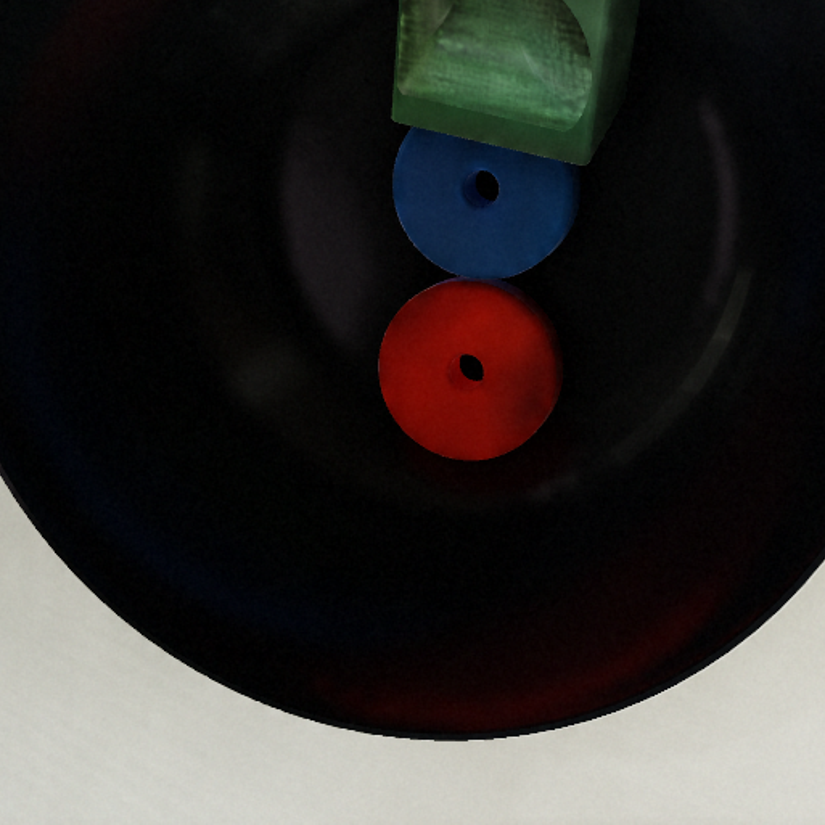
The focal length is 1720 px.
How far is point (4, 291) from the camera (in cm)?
31.6
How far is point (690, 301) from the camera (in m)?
0.343
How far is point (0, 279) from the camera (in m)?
0.316
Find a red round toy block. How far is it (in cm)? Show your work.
Pixel: (513, 417)
Opposite edges: (406, 432), (536, 302)
Size in pixels = sqrt((536 - 406)^2 + (432 - 302)^2) = 184 px
Actual size: about 3.7 cm
Distance = focal length * actual size / size in pixels = 1720 * 3.7 / 184 = 34.6 cm
